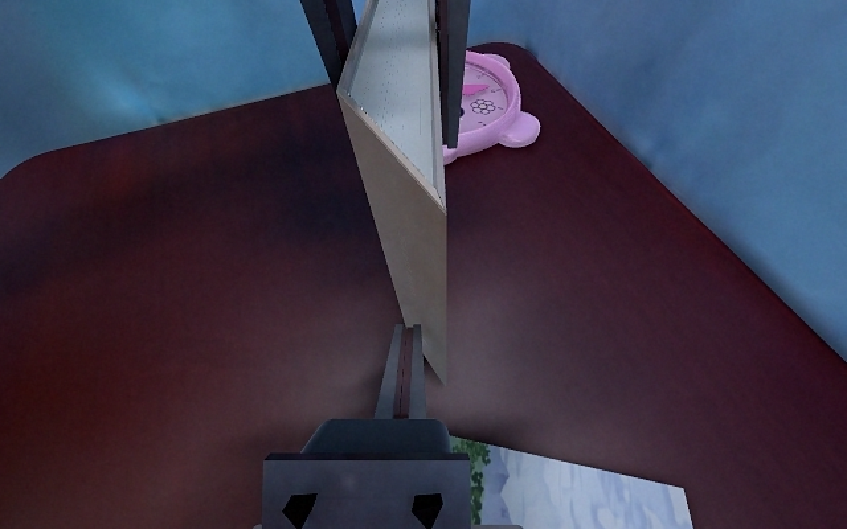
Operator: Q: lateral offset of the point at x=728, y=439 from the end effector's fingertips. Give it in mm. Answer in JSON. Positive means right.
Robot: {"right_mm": 200}
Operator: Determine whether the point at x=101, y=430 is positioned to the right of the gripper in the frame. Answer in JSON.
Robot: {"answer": false}
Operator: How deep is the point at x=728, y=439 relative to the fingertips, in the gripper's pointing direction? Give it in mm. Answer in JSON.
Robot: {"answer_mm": 18}
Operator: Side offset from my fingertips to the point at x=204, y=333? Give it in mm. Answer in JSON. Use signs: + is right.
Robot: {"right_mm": -158}
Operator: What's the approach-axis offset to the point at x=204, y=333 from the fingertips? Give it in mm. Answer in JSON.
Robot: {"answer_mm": 78}
